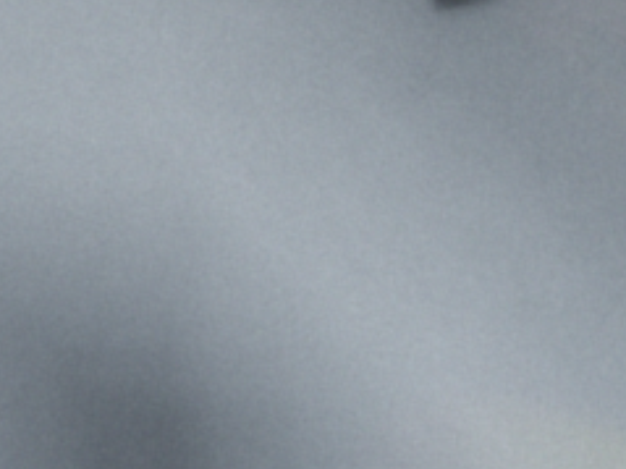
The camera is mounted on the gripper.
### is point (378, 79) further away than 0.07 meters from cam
yes

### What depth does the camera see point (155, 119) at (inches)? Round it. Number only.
6

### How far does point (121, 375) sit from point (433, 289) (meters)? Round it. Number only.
0.04

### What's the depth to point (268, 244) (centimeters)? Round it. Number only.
15

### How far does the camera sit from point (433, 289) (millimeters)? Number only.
158

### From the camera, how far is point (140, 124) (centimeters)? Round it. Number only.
15

